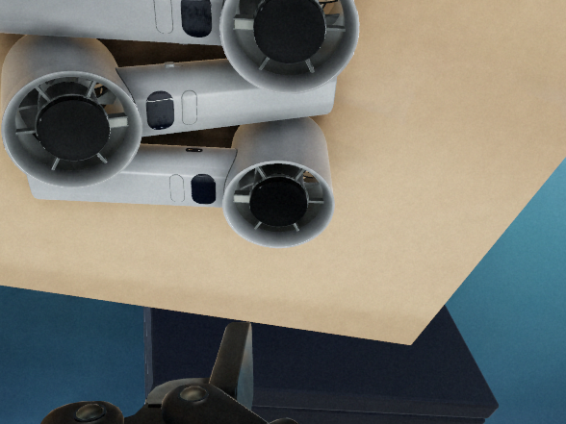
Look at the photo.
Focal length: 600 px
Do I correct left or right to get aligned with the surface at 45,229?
Left.
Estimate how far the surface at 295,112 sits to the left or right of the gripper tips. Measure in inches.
Left: 1.4 inches.
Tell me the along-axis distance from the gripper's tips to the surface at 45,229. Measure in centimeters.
Around 18.7 centimeters.
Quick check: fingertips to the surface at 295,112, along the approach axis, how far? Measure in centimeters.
Around 15.6 centimeters.
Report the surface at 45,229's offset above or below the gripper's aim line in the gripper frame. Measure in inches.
Down: 0.7 inches.
